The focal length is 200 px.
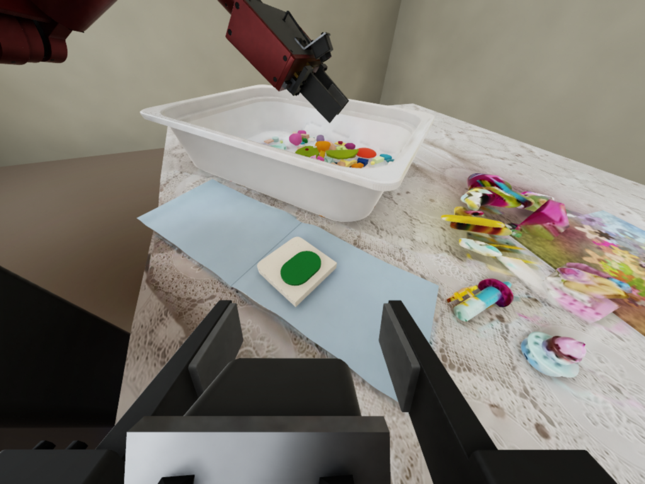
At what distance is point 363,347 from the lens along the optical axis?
0.18m

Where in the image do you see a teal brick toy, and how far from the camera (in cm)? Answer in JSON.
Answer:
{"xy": [473, 304], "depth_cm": 19.6}

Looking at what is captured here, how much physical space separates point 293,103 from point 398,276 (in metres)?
0.48

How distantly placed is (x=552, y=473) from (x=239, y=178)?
37.6 centimetres

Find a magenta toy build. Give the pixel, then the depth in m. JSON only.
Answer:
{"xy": [550, 225], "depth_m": 0.272}

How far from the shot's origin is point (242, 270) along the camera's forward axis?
228 millimetres

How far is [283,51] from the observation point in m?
0.24

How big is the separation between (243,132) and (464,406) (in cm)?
57.6

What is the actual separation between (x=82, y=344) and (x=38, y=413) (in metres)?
0.09

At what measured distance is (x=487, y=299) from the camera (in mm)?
201

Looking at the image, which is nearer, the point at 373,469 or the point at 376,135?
the point at 373,469

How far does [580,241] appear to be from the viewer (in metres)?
0.28

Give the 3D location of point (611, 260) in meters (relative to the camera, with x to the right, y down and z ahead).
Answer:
(0.381, 0.024, 0.261)

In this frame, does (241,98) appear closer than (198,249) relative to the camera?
No

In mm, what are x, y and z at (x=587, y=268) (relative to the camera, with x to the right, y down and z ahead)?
(311, 31, 233)

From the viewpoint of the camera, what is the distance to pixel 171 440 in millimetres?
20

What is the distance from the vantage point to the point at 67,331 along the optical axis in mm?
298

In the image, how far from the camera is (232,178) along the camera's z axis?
339 millimetres

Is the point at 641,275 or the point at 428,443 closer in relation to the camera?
the point at 428,443
